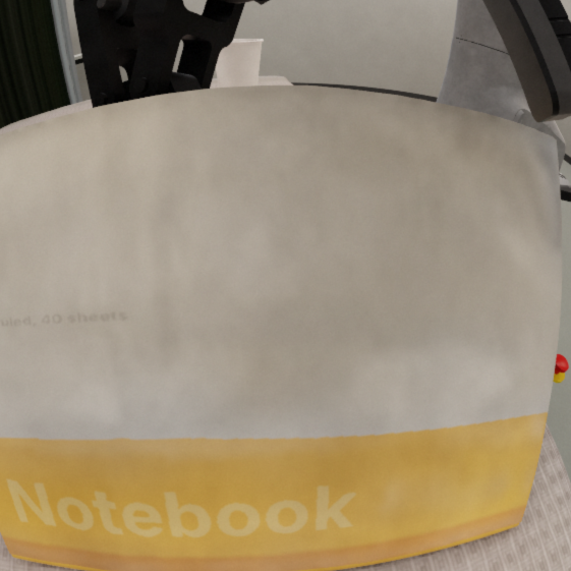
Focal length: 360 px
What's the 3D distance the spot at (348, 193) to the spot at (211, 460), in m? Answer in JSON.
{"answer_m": 0.080}
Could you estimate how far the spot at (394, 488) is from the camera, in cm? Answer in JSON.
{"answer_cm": 9.4}
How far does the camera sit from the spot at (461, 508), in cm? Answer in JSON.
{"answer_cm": 9.7}
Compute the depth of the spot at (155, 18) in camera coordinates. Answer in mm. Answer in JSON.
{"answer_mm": 76}
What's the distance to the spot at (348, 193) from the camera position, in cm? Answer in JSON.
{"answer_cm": 9.0}
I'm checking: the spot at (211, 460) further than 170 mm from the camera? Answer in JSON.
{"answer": false}
